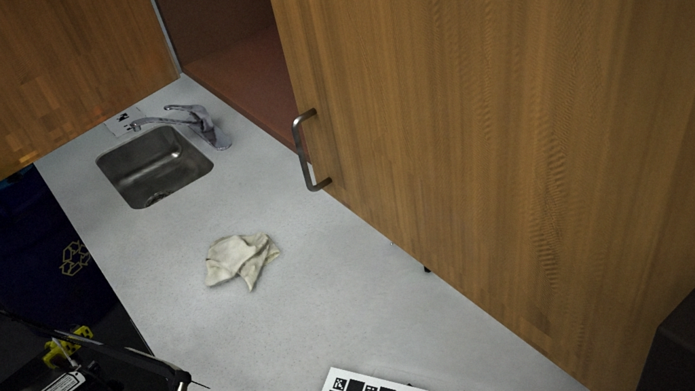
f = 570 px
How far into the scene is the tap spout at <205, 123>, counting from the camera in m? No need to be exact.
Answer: roughly 1.8 metres
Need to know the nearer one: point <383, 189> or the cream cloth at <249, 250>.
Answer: point <383, 189>
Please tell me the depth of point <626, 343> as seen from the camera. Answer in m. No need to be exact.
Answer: roughly 0.4 metres
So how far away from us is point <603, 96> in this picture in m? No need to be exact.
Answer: roughly 0.3 metres
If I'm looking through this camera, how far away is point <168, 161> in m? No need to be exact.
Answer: roughly 2.0 metres
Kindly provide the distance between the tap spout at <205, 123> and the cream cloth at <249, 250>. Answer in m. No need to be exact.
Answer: roughly 0.6 metres
